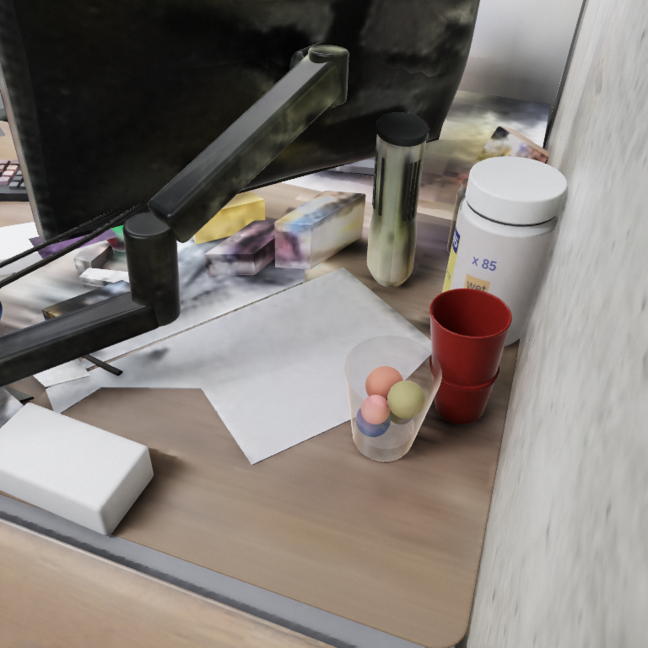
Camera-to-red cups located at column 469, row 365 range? about 59.4 centimeters
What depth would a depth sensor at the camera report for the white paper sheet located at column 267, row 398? about 67.5 centimeters
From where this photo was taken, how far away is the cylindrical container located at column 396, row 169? about 73.5 centimeters
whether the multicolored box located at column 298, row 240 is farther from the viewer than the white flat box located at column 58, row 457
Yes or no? yes
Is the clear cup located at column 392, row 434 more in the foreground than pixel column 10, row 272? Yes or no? yes
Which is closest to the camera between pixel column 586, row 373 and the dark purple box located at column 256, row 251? pixel column 586, row 373
